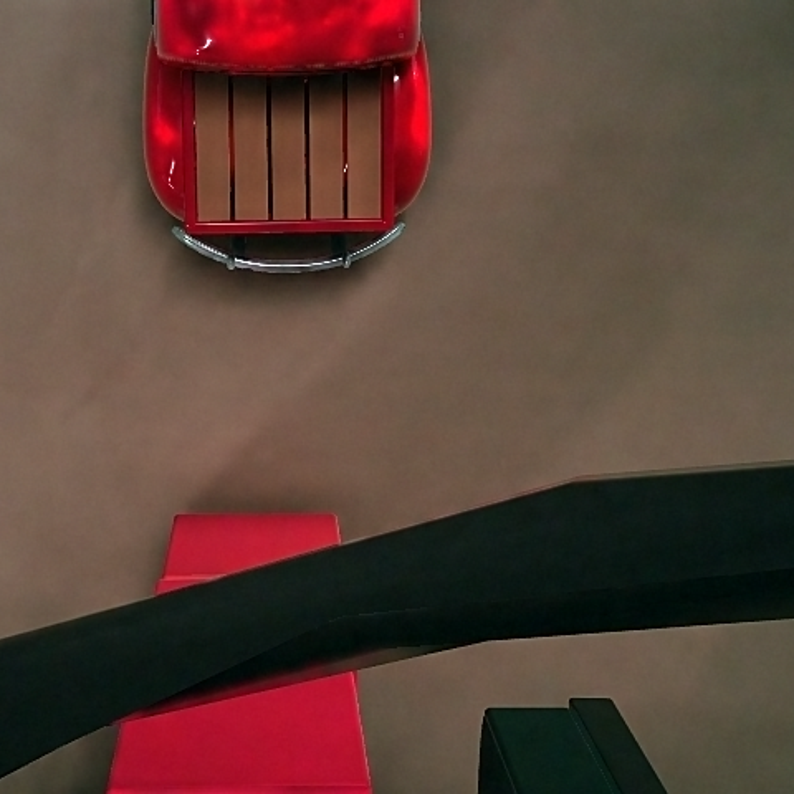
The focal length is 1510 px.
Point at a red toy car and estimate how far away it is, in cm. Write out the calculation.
Position in the image: (245, 139)
Endpoints: (143, 136), (431, 136)
Span in pixels = 431 - 143 = 288 px
Real span: about 4.8 cm
Distance = focal length * real span / span in pixels = 1510 * 4.8 / 288 = 25.2 cm
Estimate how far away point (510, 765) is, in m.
0.161
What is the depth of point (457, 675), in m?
0.295
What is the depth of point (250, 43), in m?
0.232
